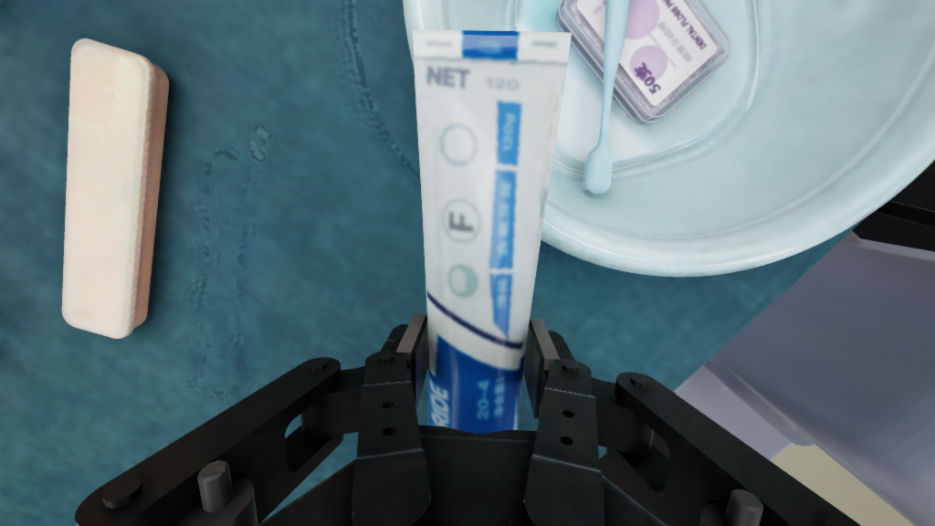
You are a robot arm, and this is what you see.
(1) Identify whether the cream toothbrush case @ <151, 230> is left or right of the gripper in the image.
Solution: For the cream toothbrush case @ <151, 230>, it's left.
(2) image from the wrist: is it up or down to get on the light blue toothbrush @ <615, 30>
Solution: Needs to go up.
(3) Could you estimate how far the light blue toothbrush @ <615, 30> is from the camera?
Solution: It's about 21.6 cm away.
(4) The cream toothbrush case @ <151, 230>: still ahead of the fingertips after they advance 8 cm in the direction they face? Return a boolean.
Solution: true
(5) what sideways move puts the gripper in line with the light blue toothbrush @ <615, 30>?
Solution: I'd say 7.8 cm to the right.
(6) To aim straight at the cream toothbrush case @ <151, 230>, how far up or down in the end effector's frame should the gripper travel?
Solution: Estimate: 2.4 cm up.
